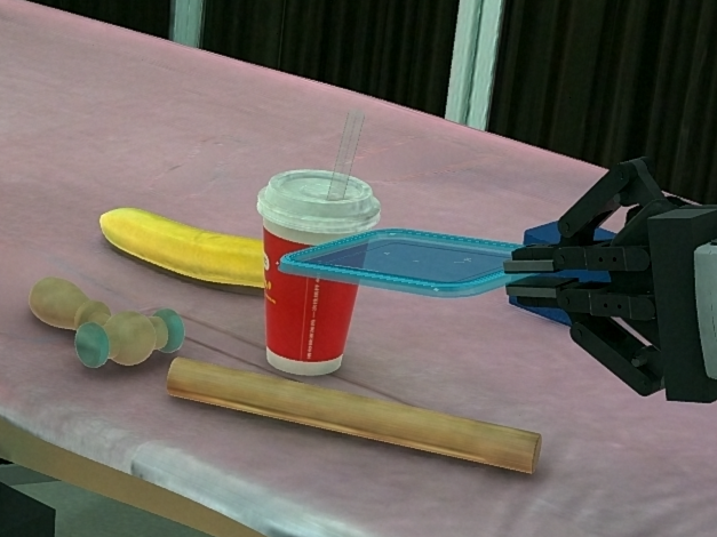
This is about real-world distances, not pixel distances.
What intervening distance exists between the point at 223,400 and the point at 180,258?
230 mm

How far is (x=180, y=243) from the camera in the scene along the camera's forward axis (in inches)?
58.06

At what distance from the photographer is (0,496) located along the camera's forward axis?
3.557 ft

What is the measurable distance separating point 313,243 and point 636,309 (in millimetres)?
318

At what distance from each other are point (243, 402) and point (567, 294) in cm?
27.9

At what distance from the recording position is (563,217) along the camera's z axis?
1063 millimetres

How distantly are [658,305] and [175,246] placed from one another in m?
0.597

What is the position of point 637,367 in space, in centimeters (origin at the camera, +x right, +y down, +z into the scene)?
(14.8, 5.3, 105.0)

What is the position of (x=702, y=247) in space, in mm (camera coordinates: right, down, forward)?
(161, -10, 923)

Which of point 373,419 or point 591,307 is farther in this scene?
point 373,419

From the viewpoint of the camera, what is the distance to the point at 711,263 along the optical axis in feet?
3.001

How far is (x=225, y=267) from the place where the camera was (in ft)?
4.791

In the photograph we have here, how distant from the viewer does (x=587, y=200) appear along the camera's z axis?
1050 millimetres

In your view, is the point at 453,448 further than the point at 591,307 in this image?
Yes

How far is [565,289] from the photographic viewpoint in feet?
3.520

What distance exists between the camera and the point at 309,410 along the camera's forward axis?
1253 millimetres

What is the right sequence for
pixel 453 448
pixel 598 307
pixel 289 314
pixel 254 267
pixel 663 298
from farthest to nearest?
1. pixel 254 267
2. pixel 289 314
3. pixel 453 448
4. pixel 598 307
5. pixel 663 298
